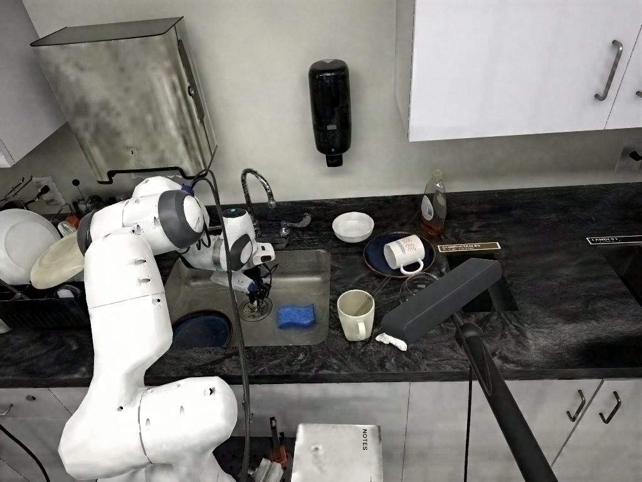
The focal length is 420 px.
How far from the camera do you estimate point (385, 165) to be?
1.33 m

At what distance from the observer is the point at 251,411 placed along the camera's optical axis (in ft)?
3.77

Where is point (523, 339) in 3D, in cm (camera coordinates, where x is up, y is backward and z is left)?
(-24.6, -103.6, -50.6)

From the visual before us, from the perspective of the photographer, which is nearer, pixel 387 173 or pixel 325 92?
pixel 325 92

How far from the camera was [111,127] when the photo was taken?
1.07 meters

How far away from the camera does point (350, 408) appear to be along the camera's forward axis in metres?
1.12

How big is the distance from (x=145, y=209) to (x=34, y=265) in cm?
68.3

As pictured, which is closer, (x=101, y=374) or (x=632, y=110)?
(x=101, y=374)

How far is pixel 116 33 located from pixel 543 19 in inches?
36.30

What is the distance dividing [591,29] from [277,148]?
2.761ft

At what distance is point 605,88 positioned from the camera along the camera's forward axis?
811mm

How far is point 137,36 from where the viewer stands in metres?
0.94

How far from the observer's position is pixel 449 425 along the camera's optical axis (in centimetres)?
115.9

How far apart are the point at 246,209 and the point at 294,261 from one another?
0.803 feet

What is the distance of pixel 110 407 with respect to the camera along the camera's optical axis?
583mm

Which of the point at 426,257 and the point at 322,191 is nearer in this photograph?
the point at 426,257

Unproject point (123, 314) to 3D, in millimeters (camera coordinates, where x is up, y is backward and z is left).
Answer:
(-105, -596, 283)

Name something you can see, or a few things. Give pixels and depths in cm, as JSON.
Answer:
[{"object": "cream plate", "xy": [63, 255], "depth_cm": 110.9}, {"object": "clear bottle", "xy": [432, 214], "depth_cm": 132.8}]
